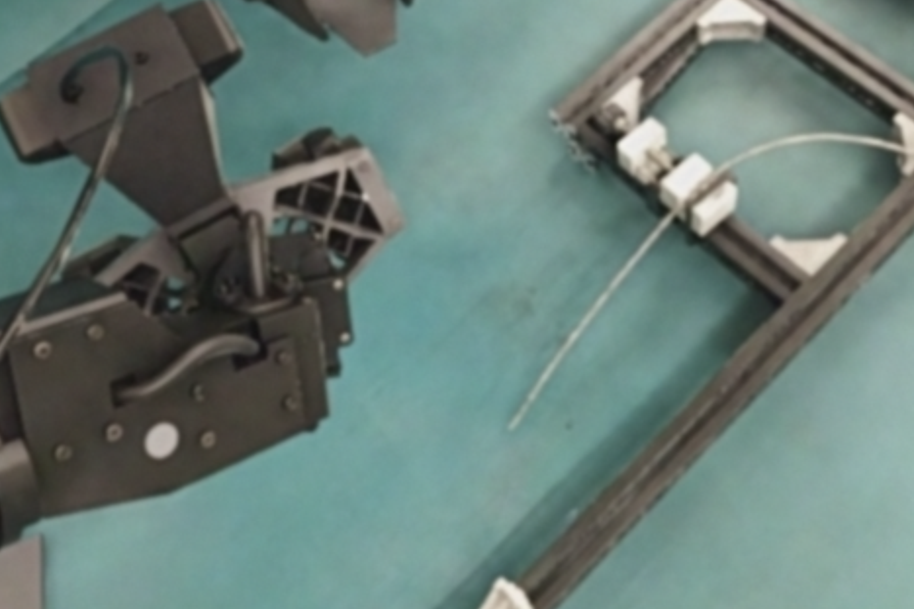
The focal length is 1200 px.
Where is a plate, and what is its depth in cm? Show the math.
Position in the image: (365, 0)
Edges: (325, 25), (396, 2)
Apparent span = √((396 - 325)² + (25 - 2)²) = 75 px
Actual span ≈ 4.3 cm
Depth = focal length · actual span / apparent span = 1200 · 4.3 / 75 = 68.8 cm
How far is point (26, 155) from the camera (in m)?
0.440
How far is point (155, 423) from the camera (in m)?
0.369
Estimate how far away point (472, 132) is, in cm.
73.9
